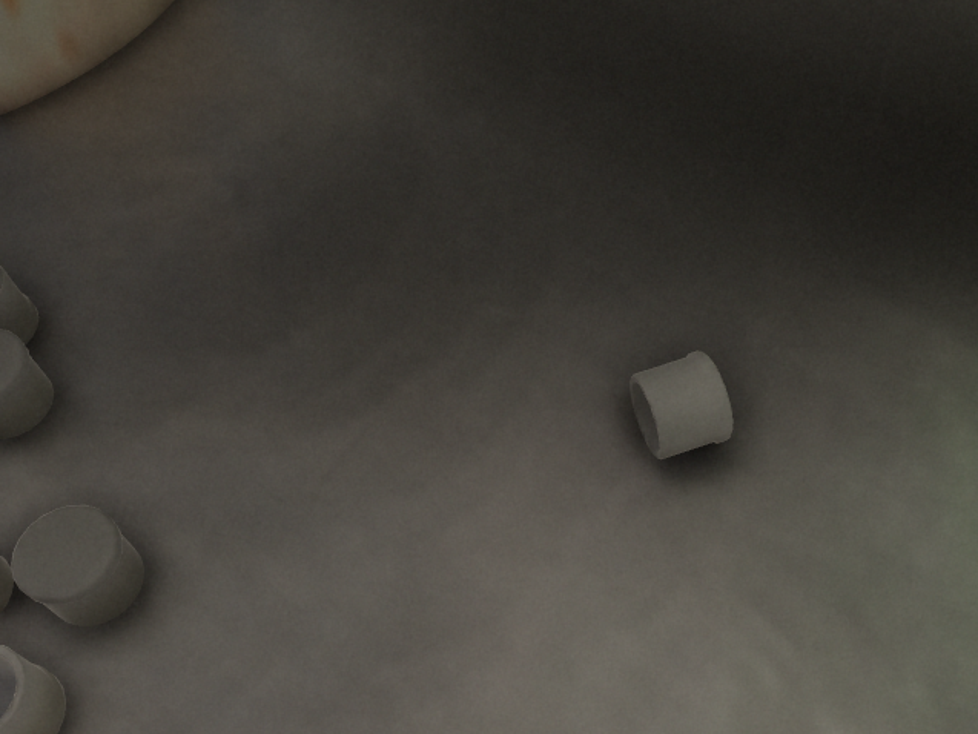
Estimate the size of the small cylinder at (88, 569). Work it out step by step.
Real size ≈ 2.5 cm
Opposite edges: (27, 528), (133, 600)
Size in the image = √((133 − 27)² + (600 − 528)²) = 128 px
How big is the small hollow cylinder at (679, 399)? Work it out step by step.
Real size ≈ 1.9 cm
Opposite edges: (667, 363), (696, 448)
Size in the image = √((696 − 667)² + (448 − 363)²) = 90 px
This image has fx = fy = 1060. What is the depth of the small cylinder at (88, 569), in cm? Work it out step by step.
Depth = focal length × real size / size in the image = 1060 × 2.5 / 128 = 20.7 cm
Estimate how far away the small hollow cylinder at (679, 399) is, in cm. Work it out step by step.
Depth = focal length × real size / size in the image = 1060 × 1.9 / 90 = 22.4 cm
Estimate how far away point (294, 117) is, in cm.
29.5
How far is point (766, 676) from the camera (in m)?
0.210
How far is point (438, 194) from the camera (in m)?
0.279
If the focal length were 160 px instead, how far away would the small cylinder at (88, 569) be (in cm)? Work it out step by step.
Depth = focal length × real size / size in the image = 160 × 2.5 / 128 = 3.1 cm
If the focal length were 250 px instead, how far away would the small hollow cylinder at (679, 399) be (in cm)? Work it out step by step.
Depth = focal length × real size / size in the image = 250 × 1.9 / 90 = 5.3 cm
